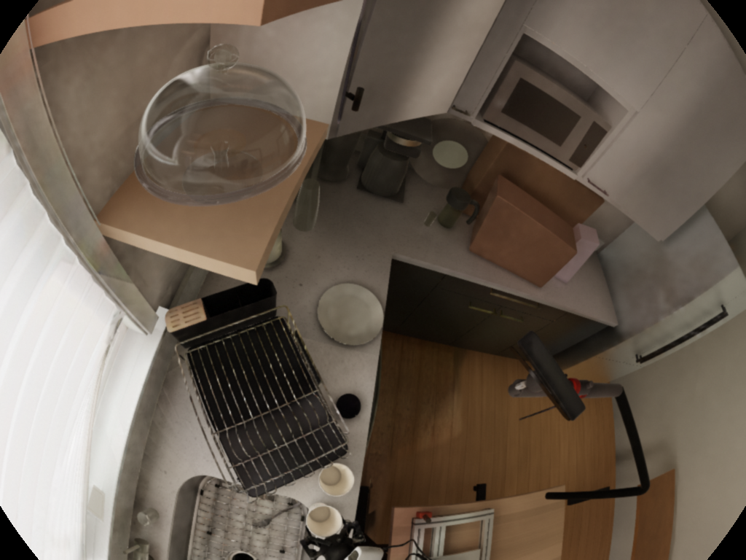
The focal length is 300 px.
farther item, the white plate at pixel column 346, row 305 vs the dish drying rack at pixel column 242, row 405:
The white plate
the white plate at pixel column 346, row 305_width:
22 cm
